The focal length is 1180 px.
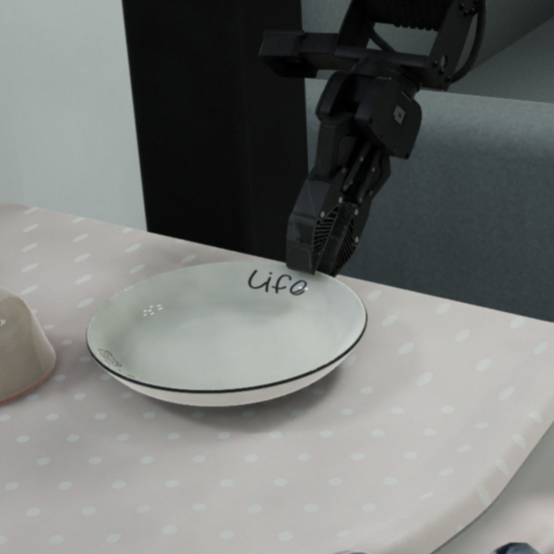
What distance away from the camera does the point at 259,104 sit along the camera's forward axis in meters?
1.325

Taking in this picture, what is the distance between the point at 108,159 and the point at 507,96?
1.042m

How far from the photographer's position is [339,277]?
1.013m

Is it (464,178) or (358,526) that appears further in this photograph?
(464,178)

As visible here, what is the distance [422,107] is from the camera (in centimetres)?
205.5

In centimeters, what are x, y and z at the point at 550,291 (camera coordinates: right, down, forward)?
(46.9, 2.5, 202.1)

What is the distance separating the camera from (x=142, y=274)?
3.417ft

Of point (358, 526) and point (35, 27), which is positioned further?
point (35, 27)

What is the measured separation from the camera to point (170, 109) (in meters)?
1.333

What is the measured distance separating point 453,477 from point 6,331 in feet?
1.120

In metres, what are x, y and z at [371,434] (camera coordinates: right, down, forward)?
(0.063, 0.105, 0.789)

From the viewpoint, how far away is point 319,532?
27.42 inches

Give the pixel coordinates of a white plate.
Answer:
(200, 307)

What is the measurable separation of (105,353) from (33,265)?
0.234 m

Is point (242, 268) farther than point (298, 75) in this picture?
No

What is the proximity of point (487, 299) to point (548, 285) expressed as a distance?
12.0 cm

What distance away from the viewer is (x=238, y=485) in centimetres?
74.4

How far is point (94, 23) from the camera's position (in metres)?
2.027
